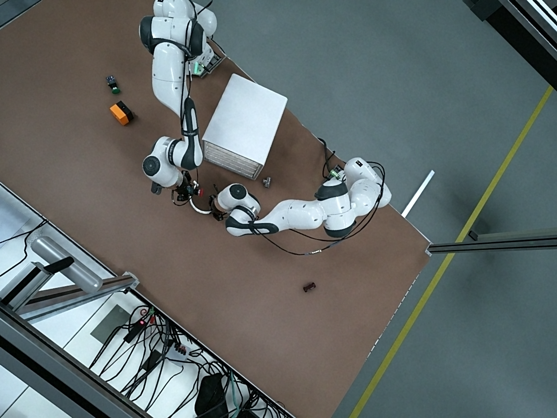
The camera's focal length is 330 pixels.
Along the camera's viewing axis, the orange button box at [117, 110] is 5.1 feet out.
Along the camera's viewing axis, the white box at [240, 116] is 4.8 feet out.
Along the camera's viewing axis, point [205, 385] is 5.0 feet out.
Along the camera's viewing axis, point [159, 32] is 3.6 feet out.
